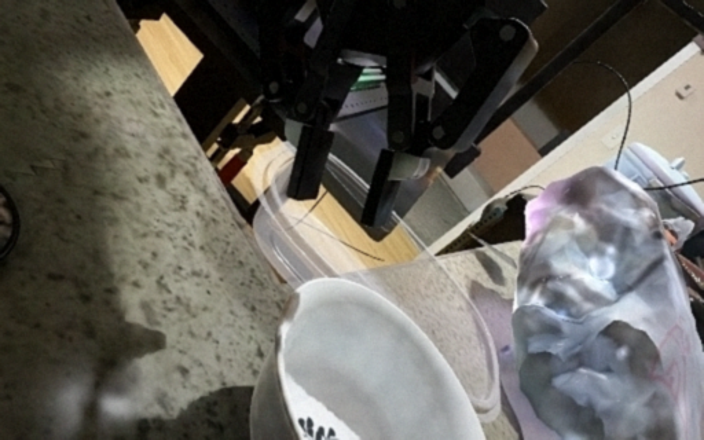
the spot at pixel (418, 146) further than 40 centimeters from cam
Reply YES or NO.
NO.
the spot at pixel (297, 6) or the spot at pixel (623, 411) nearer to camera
The spot at pixel (297, 6).
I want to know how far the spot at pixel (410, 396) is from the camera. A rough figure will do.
Roughly 31 centimeters.
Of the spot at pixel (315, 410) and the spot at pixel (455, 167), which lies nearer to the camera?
The spot at pixel (315, 410).
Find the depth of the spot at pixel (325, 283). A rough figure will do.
Roughly 28 centimeters.
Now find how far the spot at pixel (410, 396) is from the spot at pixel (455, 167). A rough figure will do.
Roughly 92 centimeters.
